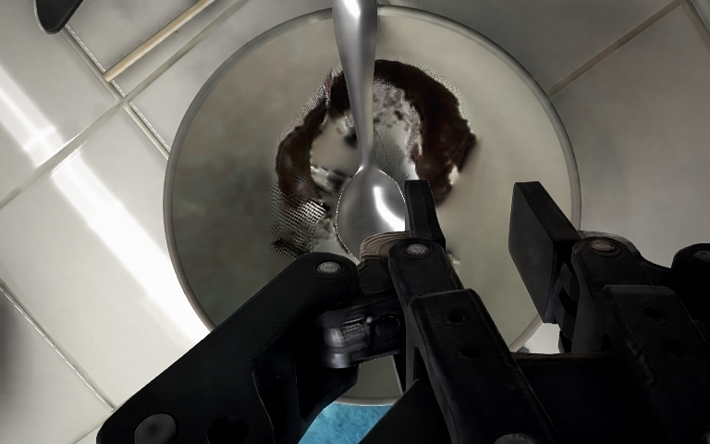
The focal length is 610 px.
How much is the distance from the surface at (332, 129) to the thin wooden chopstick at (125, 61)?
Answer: Approximately 3.7 inches
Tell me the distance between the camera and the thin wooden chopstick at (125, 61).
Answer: Approximately 10.4 inches
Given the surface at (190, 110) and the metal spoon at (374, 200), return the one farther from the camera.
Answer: The metal spoon at (374, 200)
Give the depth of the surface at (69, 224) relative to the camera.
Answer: Approximately 11.3 inches
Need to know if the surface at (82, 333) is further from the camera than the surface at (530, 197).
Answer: Yes
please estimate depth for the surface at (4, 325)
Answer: Approximately 11.9 inches
